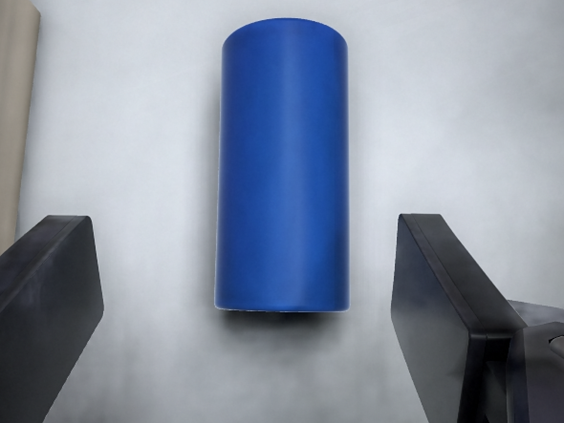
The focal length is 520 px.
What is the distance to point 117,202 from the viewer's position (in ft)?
0.440

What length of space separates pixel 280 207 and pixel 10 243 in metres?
0.073

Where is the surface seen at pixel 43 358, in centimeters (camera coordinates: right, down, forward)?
(-3.3, 2.0, 7.2)

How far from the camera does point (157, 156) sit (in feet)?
0.447

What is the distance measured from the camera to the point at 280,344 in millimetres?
129

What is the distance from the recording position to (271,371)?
12.8 cm

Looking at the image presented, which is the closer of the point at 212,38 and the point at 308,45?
the point at 308,45

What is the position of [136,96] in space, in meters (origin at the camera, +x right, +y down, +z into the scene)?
(-0.038, -0.030, 0.139)

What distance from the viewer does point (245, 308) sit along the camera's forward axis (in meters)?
0.103

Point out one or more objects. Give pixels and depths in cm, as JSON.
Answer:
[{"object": "blue cylinder", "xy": [293, 184], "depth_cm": 10.4}]

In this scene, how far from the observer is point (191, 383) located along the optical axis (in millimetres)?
127

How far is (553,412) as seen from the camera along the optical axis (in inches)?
1.62

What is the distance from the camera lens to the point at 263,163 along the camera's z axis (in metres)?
0.106

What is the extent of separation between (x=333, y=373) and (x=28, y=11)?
12.0 centimetres

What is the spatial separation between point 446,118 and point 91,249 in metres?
0.095

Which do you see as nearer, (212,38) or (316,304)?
(316,304)

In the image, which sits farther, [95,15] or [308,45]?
[95,15]

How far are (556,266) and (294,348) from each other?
6.9 cm
